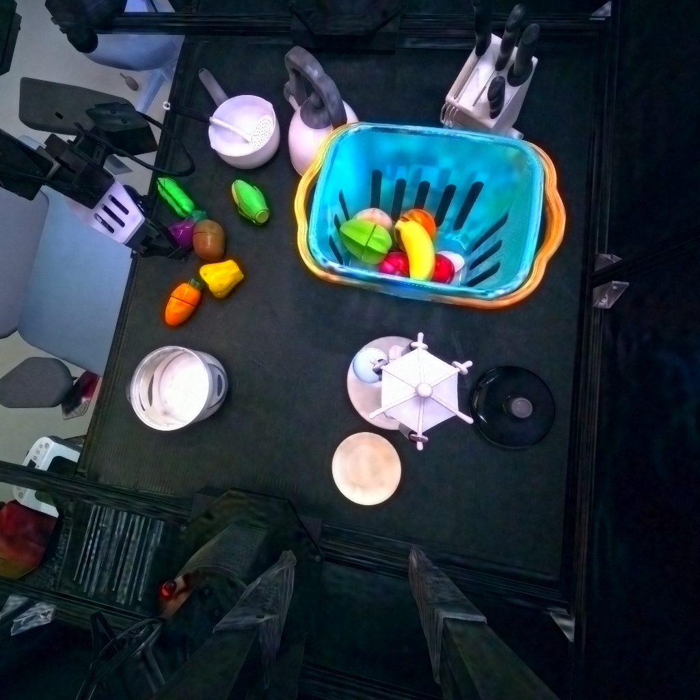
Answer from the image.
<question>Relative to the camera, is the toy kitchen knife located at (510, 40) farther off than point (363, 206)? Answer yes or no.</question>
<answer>no</answer>
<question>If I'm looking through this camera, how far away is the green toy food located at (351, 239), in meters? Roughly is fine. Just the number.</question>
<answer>0.33</answer>
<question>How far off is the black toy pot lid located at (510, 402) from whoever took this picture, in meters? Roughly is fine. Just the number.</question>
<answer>0.33</answer>
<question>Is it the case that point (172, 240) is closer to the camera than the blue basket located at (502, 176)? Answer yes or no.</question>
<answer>no</answer>
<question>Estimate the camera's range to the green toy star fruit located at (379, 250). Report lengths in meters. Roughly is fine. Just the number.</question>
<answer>0.32</answer>
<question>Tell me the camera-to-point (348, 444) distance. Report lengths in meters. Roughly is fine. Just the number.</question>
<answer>0.36</answer>
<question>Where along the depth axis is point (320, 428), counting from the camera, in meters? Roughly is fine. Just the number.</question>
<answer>0.37</answer>
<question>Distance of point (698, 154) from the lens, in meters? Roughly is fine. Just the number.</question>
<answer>0.26</answer>
